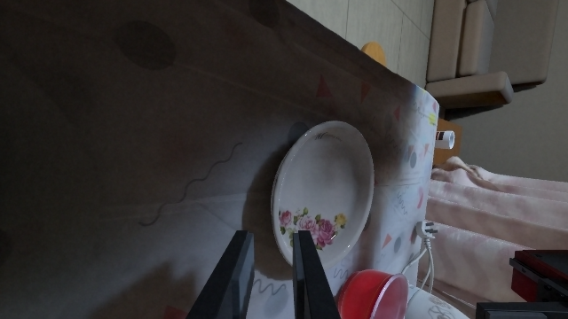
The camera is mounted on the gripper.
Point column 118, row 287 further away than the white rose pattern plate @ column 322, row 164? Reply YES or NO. NO
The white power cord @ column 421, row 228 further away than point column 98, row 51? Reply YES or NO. YES
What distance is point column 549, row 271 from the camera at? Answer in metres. 0.17 metres
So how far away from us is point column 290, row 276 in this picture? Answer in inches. 9 inches
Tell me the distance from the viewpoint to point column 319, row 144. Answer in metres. 0.22 metres
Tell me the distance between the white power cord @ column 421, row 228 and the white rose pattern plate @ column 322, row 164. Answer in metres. 0.35 metres
